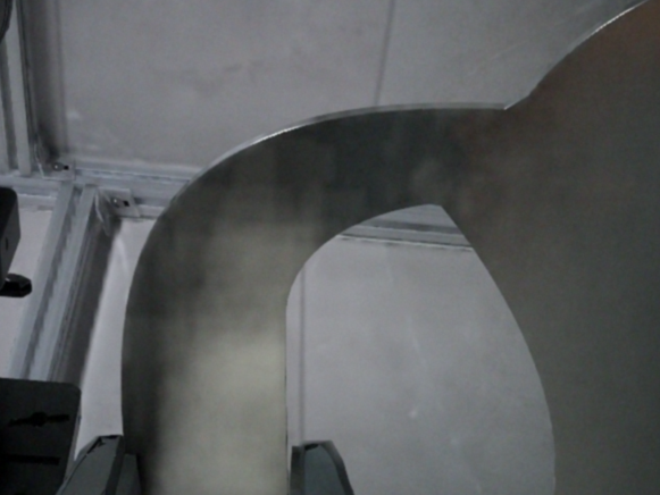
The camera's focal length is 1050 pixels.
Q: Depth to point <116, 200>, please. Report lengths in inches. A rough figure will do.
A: About 34 inches from the camera.
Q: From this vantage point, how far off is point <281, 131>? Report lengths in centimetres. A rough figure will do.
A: It's about 9 centimetres away.
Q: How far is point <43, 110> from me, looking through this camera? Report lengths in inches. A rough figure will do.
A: The depth is 33 inches.
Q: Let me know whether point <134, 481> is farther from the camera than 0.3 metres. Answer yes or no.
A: no
